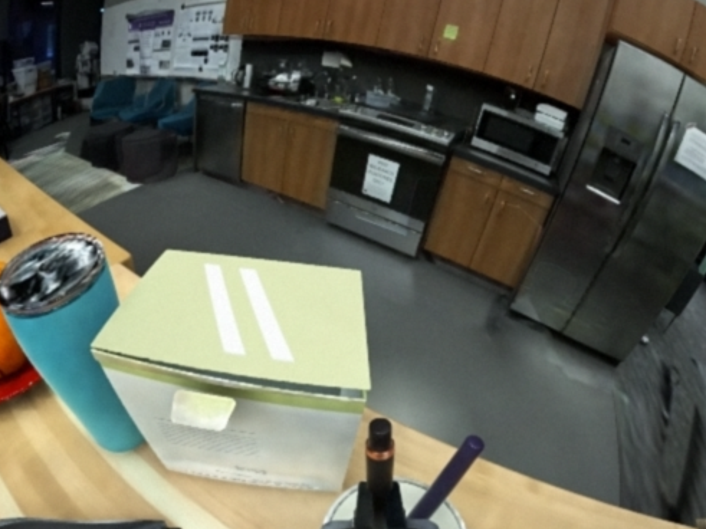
Q: Is the separation between the lidded box at (x=232, y=327) and the camera under 40 cm? (Y/N)
A: Y
Q: How far away does the spot at pixel (x=450, y=352) sit from the point where this was shot, in cm?
A: approx. 180.7 cm
Q: Tell me how far it is between the dark marker at (x=452, y=473) and the spot at pixel (x=160, y=410). In cm, please.
A: approx. 17.6 cm
Q: How far from the camera would you say the spot at pixel (x=309, y=338) is, in cm?
A: approx. 19.2 cm
Q: is the dark marker at (x=452, y=473) nearer to camera compared to the spot at pixel (x=423, y=404)
(Y/N)
A: Y
Q: What's the distance from my viewpoint to the spot at pixel (x=537, y=410), in cm?
A: approx. 153.1 cm
Q: please estimate depth for the spot at pixel (x=337, y=525)
In cm, please.
A: approx. 10.6 cm
